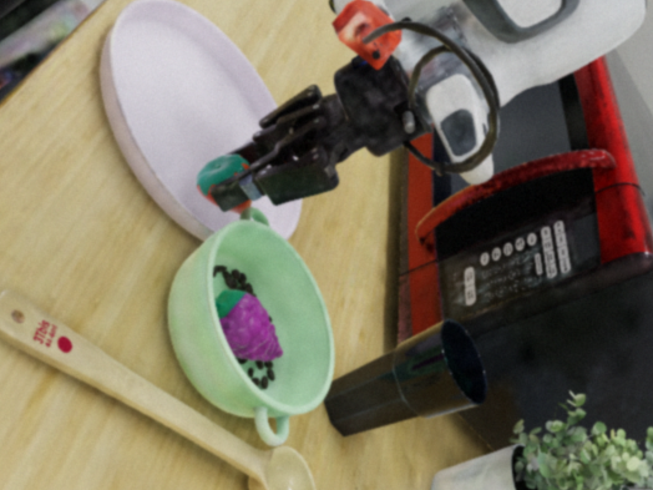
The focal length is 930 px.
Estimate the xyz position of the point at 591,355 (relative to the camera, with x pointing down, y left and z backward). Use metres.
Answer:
(0.110, -0.263, -0.916)

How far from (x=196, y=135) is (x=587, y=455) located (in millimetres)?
450

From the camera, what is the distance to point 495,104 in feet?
1.679

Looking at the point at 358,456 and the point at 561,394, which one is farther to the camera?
the point at 561,394

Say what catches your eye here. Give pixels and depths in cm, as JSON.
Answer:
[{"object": "light green pot", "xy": [308, 322], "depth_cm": 78.2}, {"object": "black cup", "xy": [367, 395], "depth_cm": 80.3}, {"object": "wooden spoon", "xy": [20, 322], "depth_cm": 56.7}]

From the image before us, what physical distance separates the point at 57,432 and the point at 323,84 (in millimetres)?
637

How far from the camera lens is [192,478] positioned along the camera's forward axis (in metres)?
0.653

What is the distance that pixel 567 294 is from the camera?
2.826 feet

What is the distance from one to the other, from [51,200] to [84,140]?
72 mm

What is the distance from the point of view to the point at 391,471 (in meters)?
0.881

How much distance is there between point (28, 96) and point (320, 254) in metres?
0.357

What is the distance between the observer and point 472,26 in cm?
65.5

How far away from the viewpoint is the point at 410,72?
2.193 feet

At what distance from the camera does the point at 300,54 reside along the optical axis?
1088 millimetres

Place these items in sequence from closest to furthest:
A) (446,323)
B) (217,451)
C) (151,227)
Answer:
(217,451) → (151,227) → (446,323)

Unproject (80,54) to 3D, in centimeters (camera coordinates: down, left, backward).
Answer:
(-15.1, 19.5, -73.7)

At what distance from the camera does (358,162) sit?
3.611ft

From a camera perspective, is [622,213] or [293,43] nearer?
[622,213]
